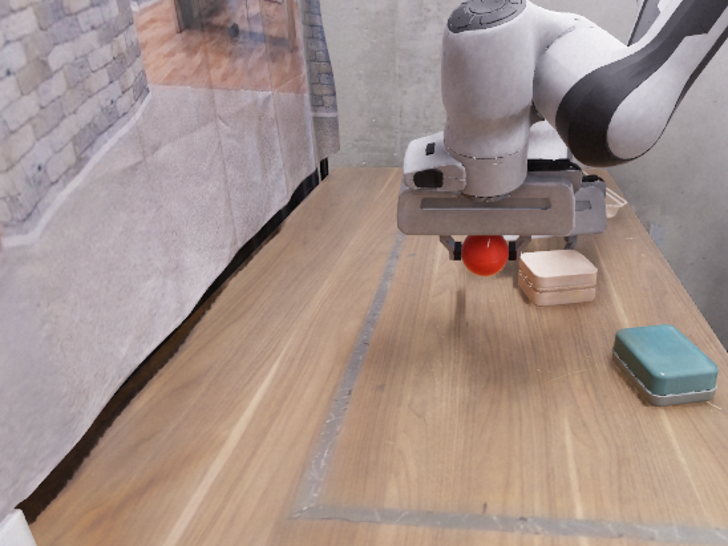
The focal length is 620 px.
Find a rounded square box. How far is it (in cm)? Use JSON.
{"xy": [566, 286], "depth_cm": 89.4}
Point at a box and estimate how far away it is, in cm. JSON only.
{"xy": [663, 401], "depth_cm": 67.0}
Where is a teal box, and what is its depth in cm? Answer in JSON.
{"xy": [668, 369], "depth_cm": 66.6}
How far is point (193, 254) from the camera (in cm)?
79.6
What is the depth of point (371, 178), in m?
1.582
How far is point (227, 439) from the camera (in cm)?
63.6
